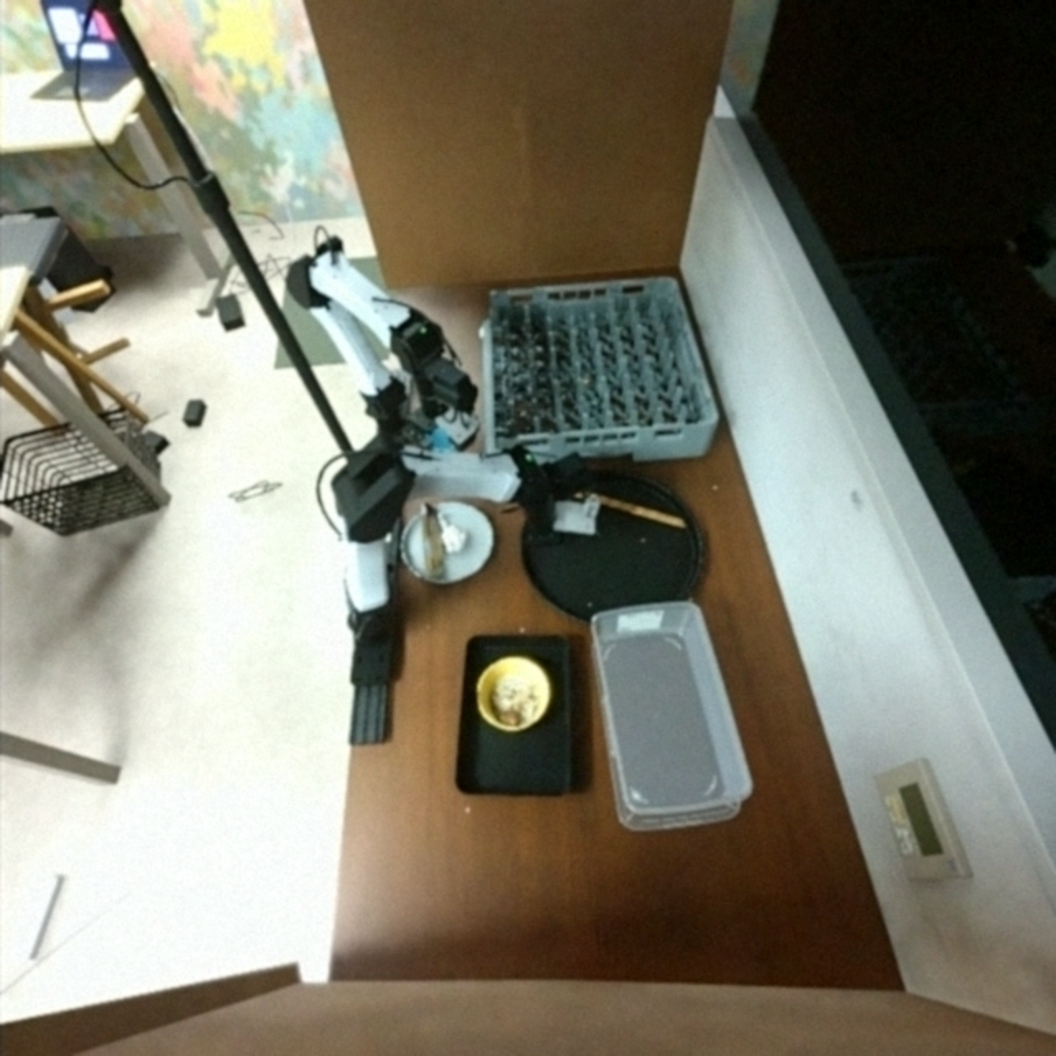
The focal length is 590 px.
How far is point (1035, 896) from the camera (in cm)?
57.7
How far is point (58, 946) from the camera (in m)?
1.508
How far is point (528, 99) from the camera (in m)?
1.297
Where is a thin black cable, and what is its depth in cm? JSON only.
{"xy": [89, 14], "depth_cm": 44.8}
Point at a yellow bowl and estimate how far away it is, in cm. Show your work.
Position in the image: (499, 670)
Edges: (478, 693), (547, 693)
Size in the image = 547 − 478 = 69 px
Real size ≈ 11.9 cm
Distance = focal length × real size ÷ size in the image = 590 × 11.9 ÷ 69 = 101.8 cm
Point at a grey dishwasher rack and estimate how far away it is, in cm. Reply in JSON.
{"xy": [575, 311], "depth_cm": 153.6}
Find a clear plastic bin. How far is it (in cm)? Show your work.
Position in the image: (690, 710)
Edges: (650, 605), (691, 809)
Size in the image = √((691 − 650)² + (809 − 605)²) = 208 px
Real size ≈ 32.6 cm
Distance = focal length × real size ÷ size in the image = 590 × 32.6 ÷ 208 = 92.5 cm
